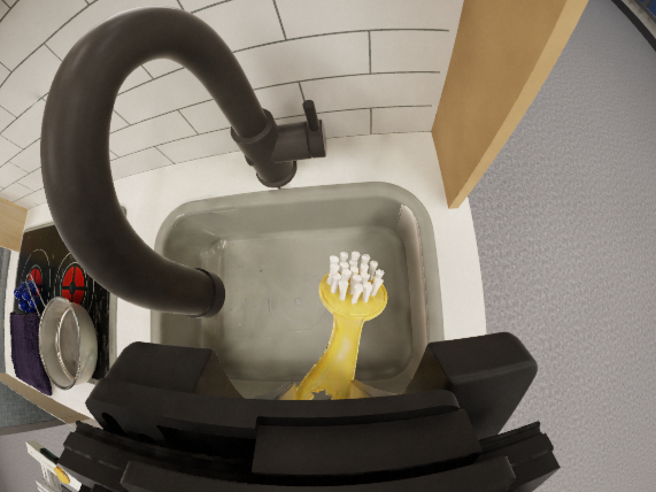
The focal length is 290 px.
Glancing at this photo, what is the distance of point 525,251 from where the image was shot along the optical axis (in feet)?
2.64

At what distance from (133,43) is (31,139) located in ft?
0.84

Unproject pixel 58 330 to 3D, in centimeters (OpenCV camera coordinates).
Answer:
(-31.7, 10.0, 23.1)

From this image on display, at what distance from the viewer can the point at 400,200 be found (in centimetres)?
22.3

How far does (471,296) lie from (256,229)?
0.680 feet

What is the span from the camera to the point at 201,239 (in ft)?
0.96

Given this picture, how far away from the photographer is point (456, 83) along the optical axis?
0.16 meters

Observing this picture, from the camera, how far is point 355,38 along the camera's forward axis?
0.14m

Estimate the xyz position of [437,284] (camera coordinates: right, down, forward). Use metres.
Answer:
(0.079, 0.028, 0.203)

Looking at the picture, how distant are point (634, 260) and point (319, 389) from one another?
1.37m

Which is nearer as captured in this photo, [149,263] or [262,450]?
[262,450]

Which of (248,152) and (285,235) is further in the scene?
(285,235)

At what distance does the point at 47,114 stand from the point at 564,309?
1.13 metres

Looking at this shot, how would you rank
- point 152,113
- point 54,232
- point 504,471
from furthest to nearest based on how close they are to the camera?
1. point 54,232
2. point 152,113
3. point 504,471

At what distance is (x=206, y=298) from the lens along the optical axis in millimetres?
132

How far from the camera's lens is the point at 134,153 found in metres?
0.24

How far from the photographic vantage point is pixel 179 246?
265 mm
